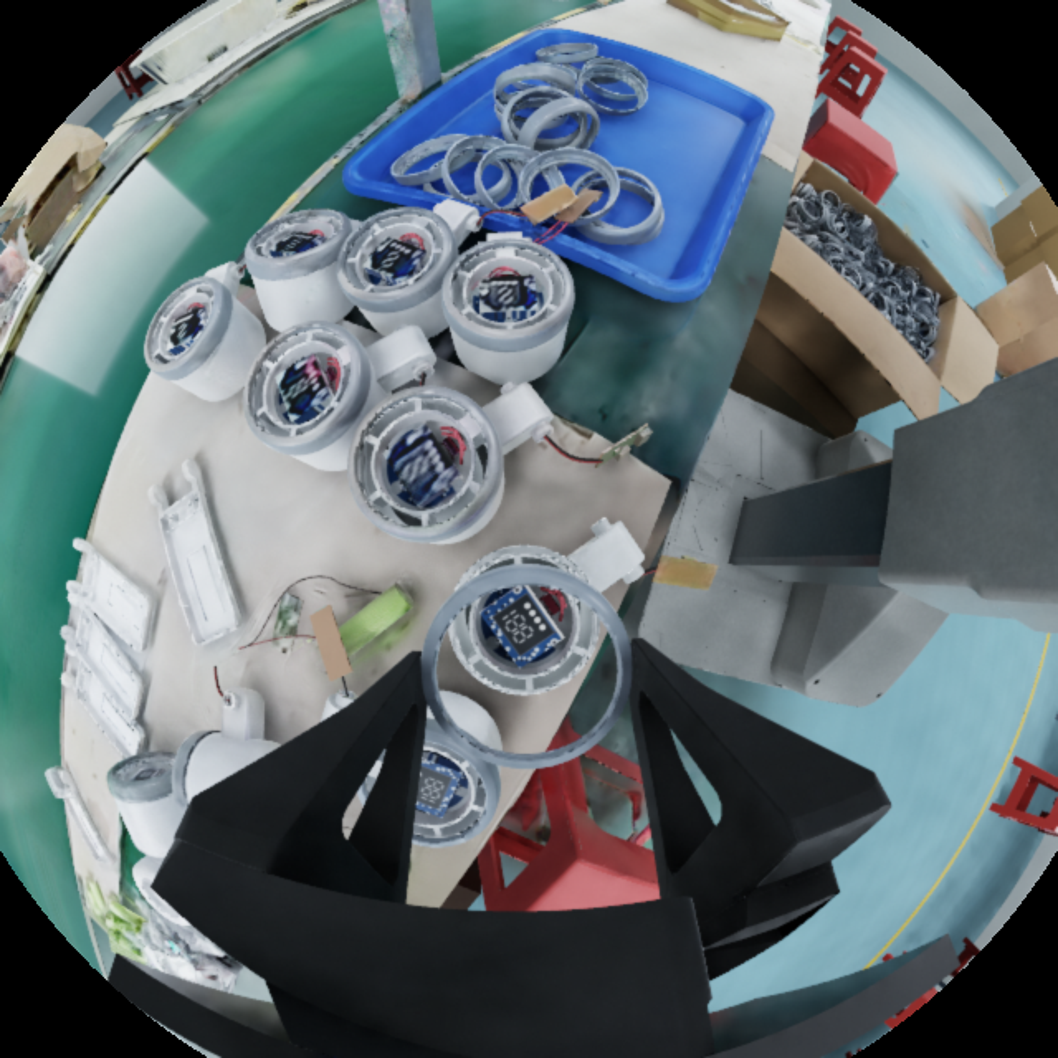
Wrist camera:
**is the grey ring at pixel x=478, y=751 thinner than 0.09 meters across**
Yep

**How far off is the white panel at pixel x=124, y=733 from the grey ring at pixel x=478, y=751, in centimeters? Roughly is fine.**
30 centimeters

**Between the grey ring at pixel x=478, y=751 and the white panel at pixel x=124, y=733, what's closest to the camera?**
The grey ring

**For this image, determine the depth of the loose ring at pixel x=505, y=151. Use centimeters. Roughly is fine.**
19 centimeters

